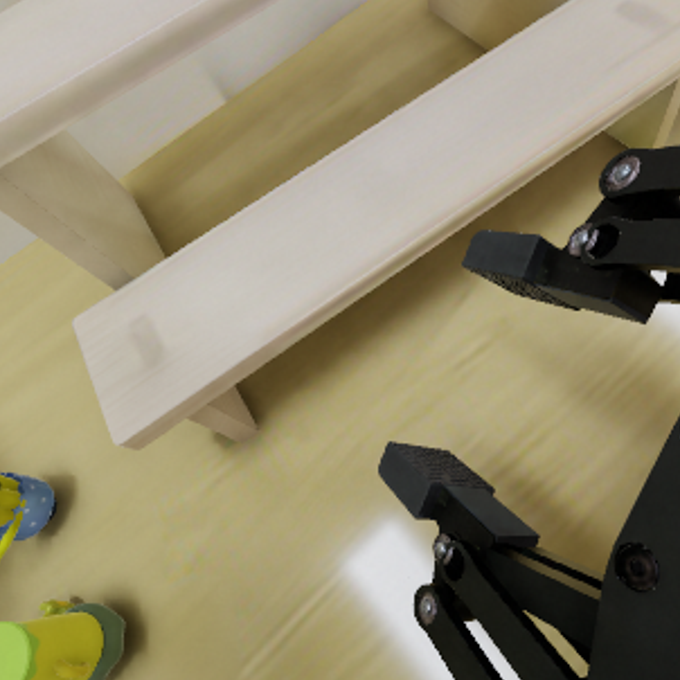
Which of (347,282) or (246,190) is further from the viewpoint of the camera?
(246,190)

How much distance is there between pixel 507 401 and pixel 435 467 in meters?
0.10

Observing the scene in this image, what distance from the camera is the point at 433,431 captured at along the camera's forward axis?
175mm

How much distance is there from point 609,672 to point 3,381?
31.8 cm

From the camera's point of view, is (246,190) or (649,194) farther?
(246,190)

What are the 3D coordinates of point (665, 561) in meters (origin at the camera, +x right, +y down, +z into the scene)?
(0.033, 0.023, 0.035)

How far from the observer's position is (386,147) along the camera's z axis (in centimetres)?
18.6

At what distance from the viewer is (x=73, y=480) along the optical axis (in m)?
0.23

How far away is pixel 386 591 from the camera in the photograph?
15.4 centimetres

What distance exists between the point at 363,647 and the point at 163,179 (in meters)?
0.30

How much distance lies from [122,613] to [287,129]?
0.905 ft

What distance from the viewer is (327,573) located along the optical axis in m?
0.17

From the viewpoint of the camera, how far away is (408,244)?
0.523 ft

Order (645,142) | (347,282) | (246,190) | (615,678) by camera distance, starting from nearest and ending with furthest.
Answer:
1. (615,678)
2. (347,282)
3. (645,142)
4. (246,190)

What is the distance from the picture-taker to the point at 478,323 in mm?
190

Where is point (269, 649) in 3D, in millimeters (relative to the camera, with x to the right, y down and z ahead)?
(-22, 120, 161)

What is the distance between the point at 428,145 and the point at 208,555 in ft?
0.63

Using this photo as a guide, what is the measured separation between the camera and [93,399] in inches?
9.96

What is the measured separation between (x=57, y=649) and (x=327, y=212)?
18.1 cm

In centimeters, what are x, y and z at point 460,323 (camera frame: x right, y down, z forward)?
(6.2, -0.6, 19.4)

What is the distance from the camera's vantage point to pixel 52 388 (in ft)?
0.88

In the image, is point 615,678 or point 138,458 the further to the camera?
point 138,458

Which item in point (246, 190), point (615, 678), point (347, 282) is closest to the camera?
point (615, 678)
